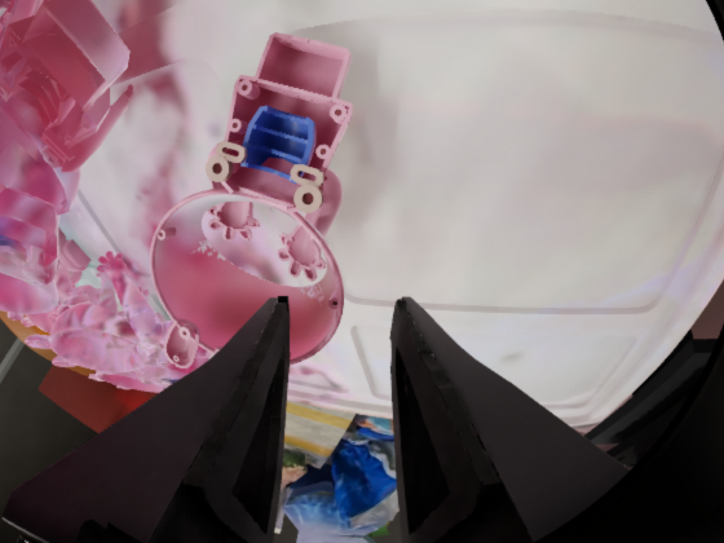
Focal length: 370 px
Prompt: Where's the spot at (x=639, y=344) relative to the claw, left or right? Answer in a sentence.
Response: Relative to the end effector, the spot at (x=639, y=344) falls on the right.

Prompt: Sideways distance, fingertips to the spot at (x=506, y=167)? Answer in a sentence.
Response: The arm's lateral step to align the jaws with the spot at (x=506, y=167) is 2.0 inches right.

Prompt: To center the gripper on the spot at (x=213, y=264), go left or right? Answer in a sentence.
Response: Relative to my fingers, the spot at (x=213, y=264) is on my left.

